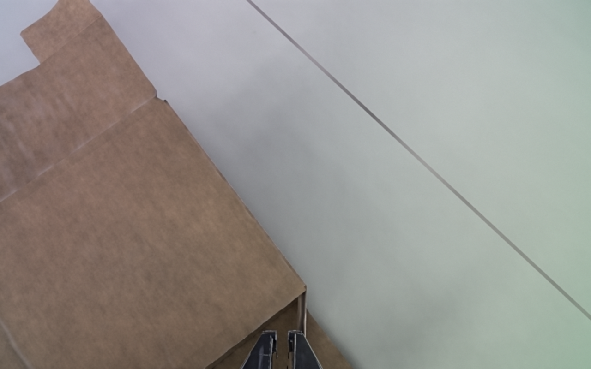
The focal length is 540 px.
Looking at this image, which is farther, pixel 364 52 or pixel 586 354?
pixel 364 52

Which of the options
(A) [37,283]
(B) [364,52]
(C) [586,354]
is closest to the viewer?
(A) [37,283]

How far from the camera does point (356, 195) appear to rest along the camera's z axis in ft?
0.68

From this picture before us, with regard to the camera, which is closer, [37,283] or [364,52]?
[37,283]

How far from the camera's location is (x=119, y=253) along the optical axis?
0.13 m

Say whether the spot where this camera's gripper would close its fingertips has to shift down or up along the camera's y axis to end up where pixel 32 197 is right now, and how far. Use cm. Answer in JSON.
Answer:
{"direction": "up", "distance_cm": 3.2}

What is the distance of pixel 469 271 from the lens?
20.0 cm

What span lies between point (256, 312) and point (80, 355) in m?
0.04

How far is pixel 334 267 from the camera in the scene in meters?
0.20

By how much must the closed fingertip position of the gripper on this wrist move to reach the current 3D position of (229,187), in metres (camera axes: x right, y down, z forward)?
(-0.014, -0.035, 0.012)

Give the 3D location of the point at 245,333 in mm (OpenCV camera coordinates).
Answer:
(-12, 36, 129)

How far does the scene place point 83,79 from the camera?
14.8cm

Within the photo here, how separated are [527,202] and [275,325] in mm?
106

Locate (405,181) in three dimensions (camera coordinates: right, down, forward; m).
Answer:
(0.042, -0.001, 0.209)

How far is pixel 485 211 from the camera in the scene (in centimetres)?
20.6

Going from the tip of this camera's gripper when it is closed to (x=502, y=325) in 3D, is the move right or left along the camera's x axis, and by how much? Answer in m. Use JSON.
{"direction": "right", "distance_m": 0.078}

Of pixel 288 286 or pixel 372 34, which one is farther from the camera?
pixel 372 34

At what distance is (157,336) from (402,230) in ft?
0.35

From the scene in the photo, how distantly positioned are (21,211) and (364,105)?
0.429 ft

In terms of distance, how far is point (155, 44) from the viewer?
0.22 meters

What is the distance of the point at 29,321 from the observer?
0.425ft

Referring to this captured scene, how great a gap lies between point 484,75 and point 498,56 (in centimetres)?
1.1

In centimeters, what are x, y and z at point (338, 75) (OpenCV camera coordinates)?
(1.7, -4.4, 21.9)

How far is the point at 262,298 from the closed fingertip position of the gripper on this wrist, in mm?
11

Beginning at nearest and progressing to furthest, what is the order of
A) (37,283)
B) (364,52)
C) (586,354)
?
(37,283) → (586,354) → (364,52)

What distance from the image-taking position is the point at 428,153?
0.21m
